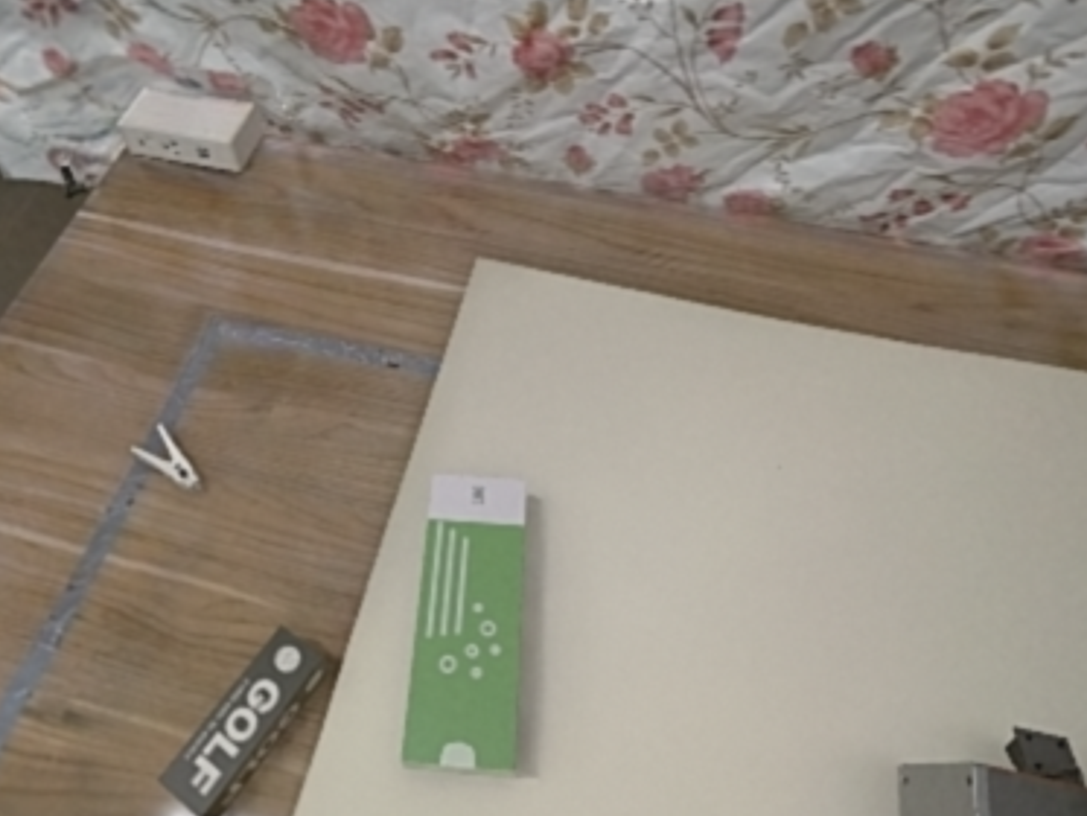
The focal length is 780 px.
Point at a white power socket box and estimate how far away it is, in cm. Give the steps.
Pixel: (214, 141)
Endpoints: (122, 118), (259, 140)
Span in pixels = sqrt((259 - 122)^2 + (140 - 118)^2) = 139 px
True span: about 15.2 cm
Distance = focal length * true span / span in pixels = 780 * 15.2 / 139 = 85.3 cm
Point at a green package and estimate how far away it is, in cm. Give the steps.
Pixel: (458, 654)
Endpoints: (458, 772), (471, 475)
Span in pixels = sqrt((471 - 458)^2 + (772 - 475)^2) = 297 px
True span: about 20.6 cm
Distance = focal length * true span / span in pixels = 780 * 20.6 / 297 = 54.1 cm
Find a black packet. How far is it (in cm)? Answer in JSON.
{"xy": [284, 680], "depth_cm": 55.9}
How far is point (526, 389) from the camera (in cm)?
71.3
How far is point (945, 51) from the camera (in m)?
0.65
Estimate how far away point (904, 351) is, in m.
0.72
